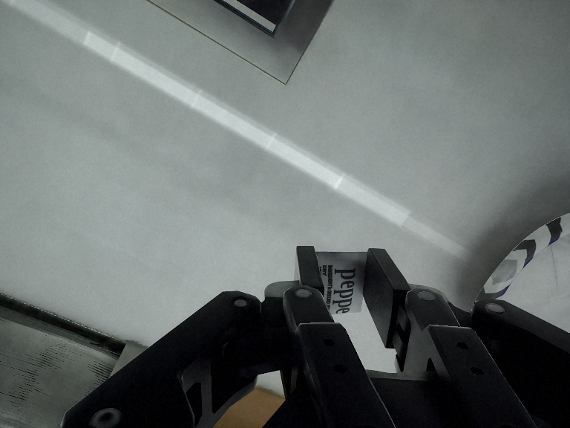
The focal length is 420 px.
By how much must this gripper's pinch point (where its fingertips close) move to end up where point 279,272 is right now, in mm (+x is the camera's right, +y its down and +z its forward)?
(-25, 12, 83)

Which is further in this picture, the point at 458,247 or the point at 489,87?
the point at 458,247

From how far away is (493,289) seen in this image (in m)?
0.225

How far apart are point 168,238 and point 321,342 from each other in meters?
0.168

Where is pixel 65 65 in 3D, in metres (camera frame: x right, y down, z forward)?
(-0.109, -0.073, 0.210)

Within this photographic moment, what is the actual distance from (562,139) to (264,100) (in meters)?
0.166

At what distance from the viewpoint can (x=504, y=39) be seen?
8.49 inches

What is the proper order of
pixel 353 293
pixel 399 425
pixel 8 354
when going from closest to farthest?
pixel 399 425, pixel 353 293, pixel 8 354

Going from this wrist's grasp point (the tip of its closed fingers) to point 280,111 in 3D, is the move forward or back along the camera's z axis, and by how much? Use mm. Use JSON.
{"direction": "forward", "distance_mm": 50}

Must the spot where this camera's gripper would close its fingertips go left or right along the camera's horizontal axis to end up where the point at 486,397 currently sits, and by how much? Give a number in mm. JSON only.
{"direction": "right", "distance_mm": 18}

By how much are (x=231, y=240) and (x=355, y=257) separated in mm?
97

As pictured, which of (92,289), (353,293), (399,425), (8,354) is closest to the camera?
(399,425)

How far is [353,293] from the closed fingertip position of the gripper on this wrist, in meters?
0.012

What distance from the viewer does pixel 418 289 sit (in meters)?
0.131

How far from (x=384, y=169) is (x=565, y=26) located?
0.114 metres

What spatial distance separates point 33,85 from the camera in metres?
0.212

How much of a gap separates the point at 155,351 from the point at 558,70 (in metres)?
0.239

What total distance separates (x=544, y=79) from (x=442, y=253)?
108 mm

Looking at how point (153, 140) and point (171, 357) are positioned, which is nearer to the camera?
point (171, 357)

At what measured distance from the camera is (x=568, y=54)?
22.0 centimetres

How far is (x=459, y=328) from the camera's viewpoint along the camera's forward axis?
0.105 metres

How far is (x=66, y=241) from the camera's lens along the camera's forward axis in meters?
0.242

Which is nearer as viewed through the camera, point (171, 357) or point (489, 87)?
point (171, 357)

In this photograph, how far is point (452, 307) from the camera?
5.21 inches

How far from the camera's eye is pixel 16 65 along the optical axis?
0.209 metres

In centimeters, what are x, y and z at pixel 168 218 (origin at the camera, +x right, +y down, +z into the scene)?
(-6.6, 0.3, 24.0)

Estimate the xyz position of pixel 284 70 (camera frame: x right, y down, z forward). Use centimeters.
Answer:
(0.0, -7.3, 21.4)
